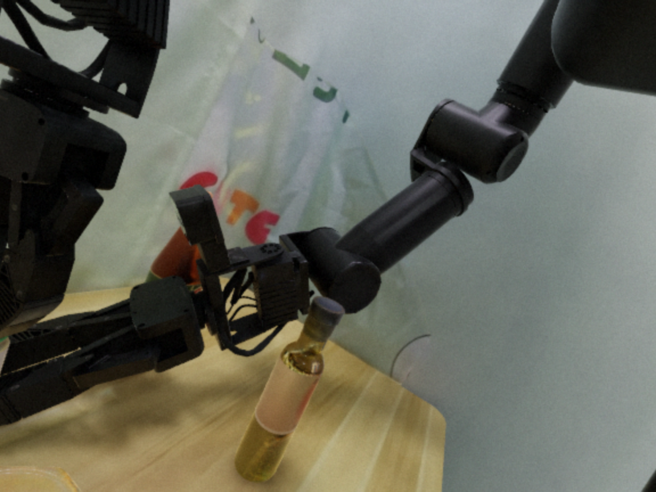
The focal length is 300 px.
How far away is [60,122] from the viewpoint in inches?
8.08

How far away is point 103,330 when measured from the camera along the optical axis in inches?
12.38

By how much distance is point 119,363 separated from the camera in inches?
10.56

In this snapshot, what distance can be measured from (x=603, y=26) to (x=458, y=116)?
25.6 cm

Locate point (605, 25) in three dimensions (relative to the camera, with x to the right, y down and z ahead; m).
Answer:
(0.141, -0.110, 0.138)

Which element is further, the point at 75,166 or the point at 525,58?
the point at 525,58

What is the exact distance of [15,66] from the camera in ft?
0.622

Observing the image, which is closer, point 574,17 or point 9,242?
point 574,17

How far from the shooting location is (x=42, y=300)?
242 millimetres

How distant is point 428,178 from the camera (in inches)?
15.76

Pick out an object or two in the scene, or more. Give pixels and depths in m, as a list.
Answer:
- oil bottle (294, 380): 0.279 m

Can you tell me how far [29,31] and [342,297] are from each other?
1.067 feet

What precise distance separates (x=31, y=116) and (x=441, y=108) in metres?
0.406

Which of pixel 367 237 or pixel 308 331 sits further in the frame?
pixel 367 237

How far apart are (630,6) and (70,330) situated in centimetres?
45.2

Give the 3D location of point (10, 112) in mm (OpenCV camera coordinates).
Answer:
(-183, -78, 202)

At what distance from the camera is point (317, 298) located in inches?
11.47

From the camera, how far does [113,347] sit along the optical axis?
0.290m
